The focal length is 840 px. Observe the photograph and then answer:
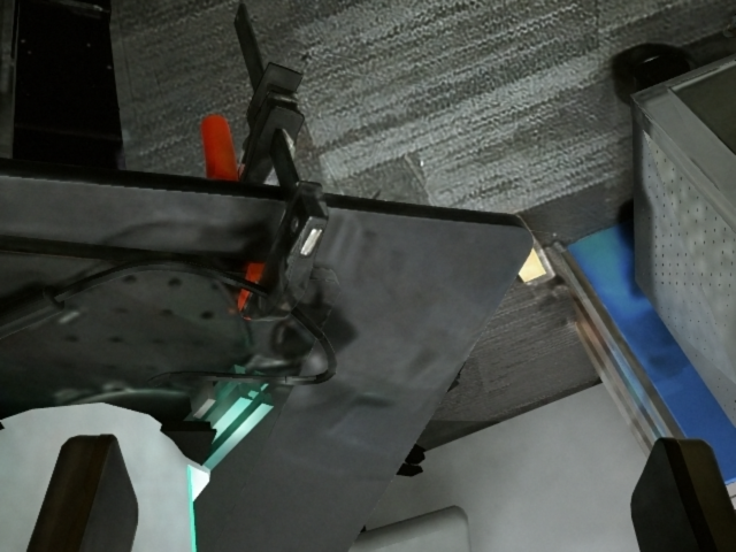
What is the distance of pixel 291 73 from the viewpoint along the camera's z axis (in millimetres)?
522

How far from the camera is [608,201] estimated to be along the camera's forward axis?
5.714ft

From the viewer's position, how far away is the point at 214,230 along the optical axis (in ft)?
1.587

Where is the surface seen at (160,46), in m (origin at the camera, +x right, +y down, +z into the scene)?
(-0.309, -0.341, 1.249)

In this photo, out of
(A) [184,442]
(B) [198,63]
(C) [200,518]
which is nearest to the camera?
(A) [184,442]

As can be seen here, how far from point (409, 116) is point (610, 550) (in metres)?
1.104

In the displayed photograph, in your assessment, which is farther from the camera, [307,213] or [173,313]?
[173,313]

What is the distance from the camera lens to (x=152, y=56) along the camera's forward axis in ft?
4.126

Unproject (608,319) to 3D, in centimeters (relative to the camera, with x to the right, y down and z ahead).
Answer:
(48.1, 8.6, 167.7)

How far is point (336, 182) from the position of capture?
151.8 cm

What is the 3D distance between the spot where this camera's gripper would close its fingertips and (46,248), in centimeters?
36.0

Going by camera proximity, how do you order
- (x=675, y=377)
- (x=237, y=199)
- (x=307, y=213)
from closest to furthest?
(x=307, y=213) < (x=237, y=199) < (x=675, y=377)

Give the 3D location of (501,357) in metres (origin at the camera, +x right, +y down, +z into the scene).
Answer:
(0.324, 0.196, 2.031)

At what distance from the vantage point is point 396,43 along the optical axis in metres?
1.348

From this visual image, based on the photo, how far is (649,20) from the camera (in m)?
1.445

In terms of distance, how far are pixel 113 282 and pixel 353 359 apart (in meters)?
0.197

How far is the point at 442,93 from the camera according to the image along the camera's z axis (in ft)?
4.728

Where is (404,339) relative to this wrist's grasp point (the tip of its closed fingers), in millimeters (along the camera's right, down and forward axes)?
(23, 25, 471)

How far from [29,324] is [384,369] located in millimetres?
261

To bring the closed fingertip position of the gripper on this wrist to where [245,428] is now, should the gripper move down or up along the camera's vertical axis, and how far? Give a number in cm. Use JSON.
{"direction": "down", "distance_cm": 7.9}

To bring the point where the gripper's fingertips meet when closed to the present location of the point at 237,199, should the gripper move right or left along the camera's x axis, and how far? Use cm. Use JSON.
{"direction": "left", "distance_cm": 7.6}

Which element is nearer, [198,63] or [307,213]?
[307,213]

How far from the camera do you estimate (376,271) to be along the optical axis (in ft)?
1.797

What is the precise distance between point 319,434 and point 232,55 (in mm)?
800

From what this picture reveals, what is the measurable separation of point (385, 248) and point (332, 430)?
191 mm

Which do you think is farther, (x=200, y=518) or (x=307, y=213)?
(x=200, y=518)

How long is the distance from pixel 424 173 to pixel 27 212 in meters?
1.164
